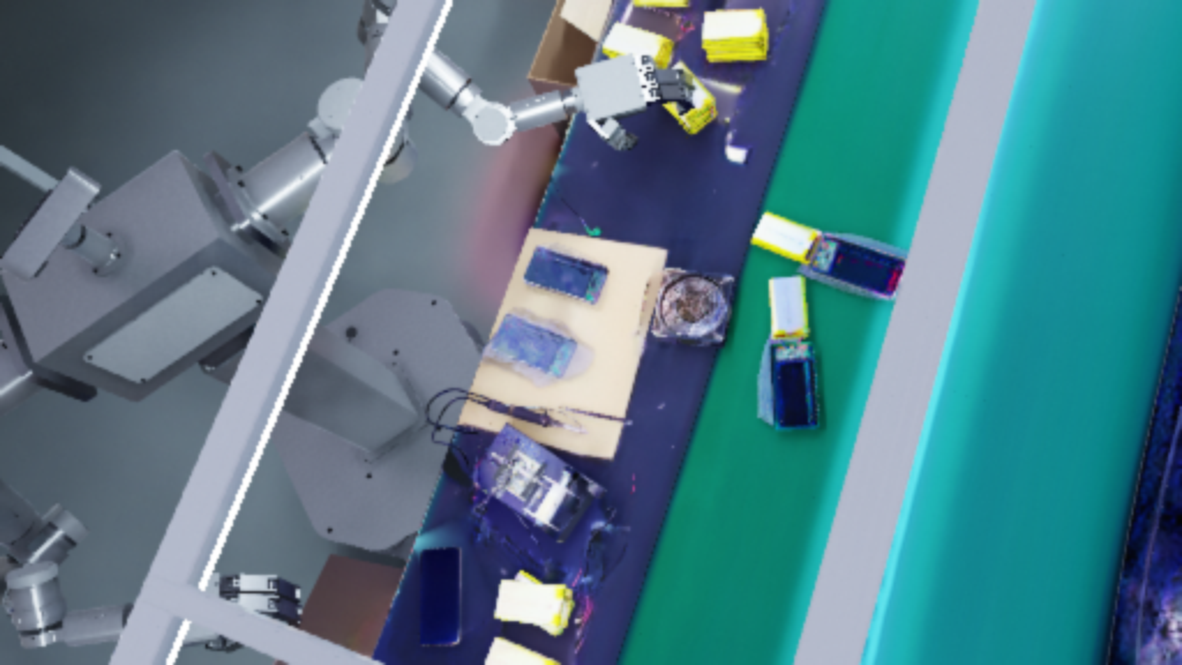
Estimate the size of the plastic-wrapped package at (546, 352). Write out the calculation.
True size ≈ 18.5 cm
Edges: (497, 330), (586, 370)
Size in the image = sqrt((586 - 497)^2 + (370 - 330)^2) = 98 px
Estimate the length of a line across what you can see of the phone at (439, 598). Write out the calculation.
True size ≈ 16.6 cm
Edges: (439, 547), (439, 645)
Size in the image = 645 - 547 = 98 px
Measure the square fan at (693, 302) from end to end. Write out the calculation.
True size ≈ 13.0 cm
Edges: (687, 343), (699, 272)
Size in the image = sqrt((699 - 687)^2 + (343 - 272)^2) = 72 px
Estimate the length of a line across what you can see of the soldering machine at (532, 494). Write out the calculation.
True size ≈ 20.6 cm
Edges: (477, 457), (574, 523)
Size in the image = sqrt((574 - 477)^2 + (523 - 457)^2) = 117 px
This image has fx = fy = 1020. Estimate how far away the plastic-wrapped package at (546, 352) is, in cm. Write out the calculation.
Depth = focal length * true size / size in the image = 1020 * 18.5 / 98 = 192.6 cm
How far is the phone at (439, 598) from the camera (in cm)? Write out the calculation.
Depth = focal length * true size / size in the image = 1020 * 16.6 / 98 = 172.8 cm
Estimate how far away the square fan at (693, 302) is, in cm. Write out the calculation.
Depth = focal length * true size / size in the image = 1020 * 13.0 / 72 = 184.2 cm
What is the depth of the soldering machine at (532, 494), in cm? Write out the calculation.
Depth = focal length * true size / size in the image = 1020 * 20.6 / 117 = 179.6 cm
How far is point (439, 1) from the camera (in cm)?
102.1
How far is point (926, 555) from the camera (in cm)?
163.1
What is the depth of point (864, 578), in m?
0.59
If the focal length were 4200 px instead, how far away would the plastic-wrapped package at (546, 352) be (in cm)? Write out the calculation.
Depth = focal length * true size / size in the image = 4200 * 18.5 / 98 = 792.9 cm
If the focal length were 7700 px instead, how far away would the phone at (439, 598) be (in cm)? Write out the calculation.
Depth = focal length * true size / size in the image = 7700 * 16.6 / 98 = 1304.3 cm
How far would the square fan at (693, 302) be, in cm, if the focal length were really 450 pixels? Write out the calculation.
Depth = focal length * true size / size in the image = 450 * 13.0 / 72 = 81.2 cm
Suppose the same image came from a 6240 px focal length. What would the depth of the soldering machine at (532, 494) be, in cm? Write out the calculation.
Depth = focal length * true size / size in the image = 6240 * 20.6 / 117 = 1098.7 cm
